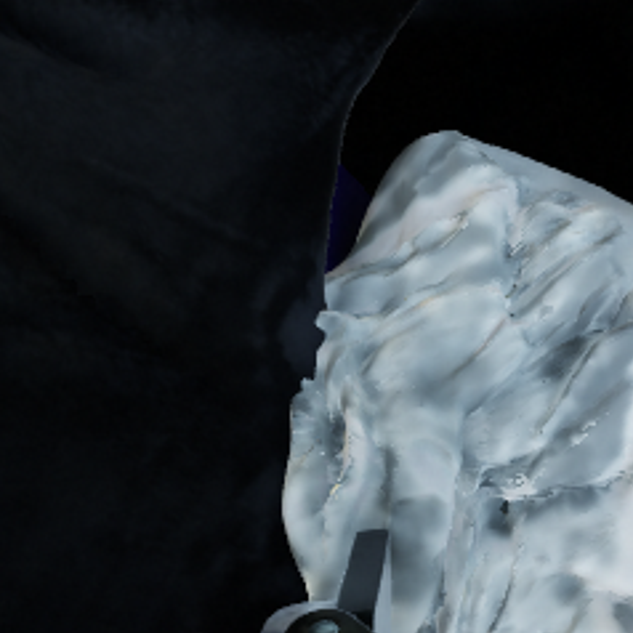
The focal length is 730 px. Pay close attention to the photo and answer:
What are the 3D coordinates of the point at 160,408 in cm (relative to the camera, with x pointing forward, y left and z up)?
(15.1, 3.0, -1.9)

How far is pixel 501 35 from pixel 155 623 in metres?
0.283

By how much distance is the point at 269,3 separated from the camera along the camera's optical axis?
168 mm

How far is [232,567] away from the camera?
14.8cm

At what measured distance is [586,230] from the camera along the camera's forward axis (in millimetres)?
158

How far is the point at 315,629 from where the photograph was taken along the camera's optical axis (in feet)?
0.342

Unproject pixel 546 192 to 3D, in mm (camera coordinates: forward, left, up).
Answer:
(180, -58, 30)

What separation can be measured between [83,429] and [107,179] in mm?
47

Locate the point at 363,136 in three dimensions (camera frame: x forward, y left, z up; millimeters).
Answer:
(427, -29, 98)

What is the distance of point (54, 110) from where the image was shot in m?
0.150

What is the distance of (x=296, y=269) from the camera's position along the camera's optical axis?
0.160 m

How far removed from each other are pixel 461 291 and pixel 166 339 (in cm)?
6.3

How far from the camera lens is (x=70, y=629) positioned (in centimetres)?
13.8

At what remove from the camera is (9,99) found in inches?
5.81

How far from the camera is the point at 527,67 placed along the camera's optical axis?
33.6 centimetres

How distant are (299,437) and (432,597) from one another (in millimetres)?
45
